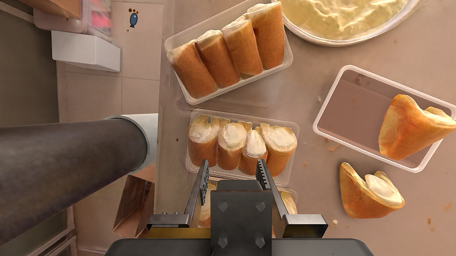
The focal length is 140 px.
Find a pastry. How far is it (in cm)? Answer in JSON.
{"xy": [192, 70], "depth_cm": 23.4}
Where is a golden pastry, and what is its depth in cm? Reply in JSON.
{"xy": [361, 204], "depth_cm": 25.3}
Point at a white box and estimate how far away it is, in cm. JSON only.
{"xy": [78, 44], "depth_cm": 101.0}
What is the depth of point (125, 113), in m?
1.273
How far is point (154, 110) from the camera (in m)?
1.248
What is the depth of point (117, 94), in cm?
125.7
